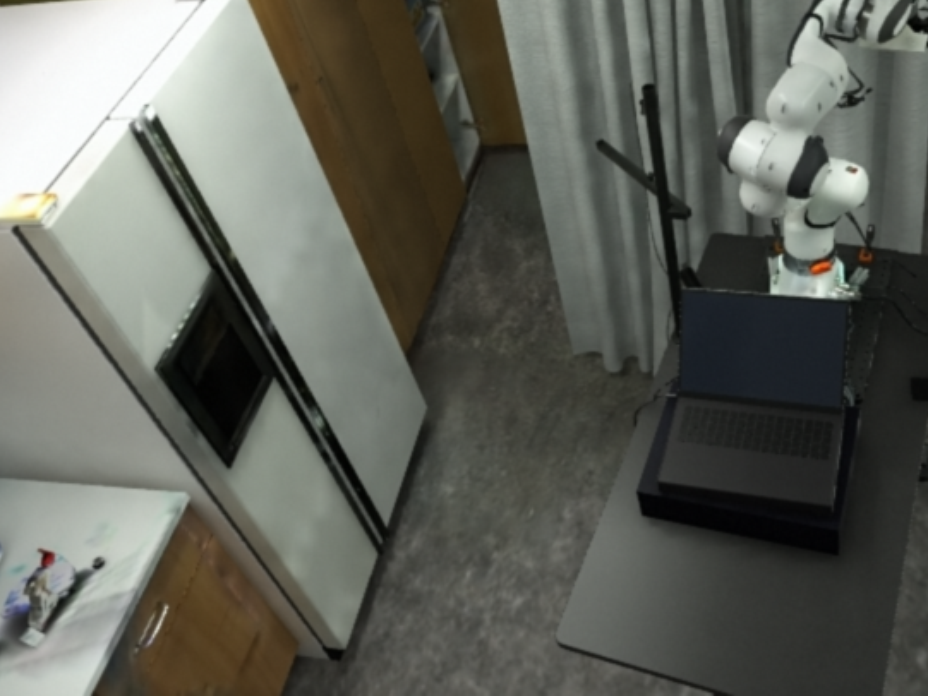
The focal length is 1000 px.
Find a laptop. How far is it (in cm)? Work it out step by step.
Location: (772, 431)
Endpoints: (744, 503), (767, 293)
Apparent size = √((767 - 744)² + (503 - 293)²) = 211 px
Physical size ≈ 42.3 cm
Distance from the camera = focal length · physical size / apparent size = 1000 · 42.3 / 211 = 200.5 cm
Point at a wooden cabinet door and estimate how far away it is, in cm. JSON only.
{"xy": [362, 107], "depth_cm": 319.2}
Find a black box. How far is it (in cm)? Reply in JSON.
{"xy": [786, 528], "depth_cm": 194.1}
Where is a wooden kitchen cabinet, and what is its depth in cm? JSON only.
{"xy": [192, 532], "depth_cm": 235.1}
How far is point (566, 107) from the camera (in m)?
2.685
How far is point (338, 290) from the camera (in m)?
2.750
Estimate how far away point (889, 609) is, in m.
1.850
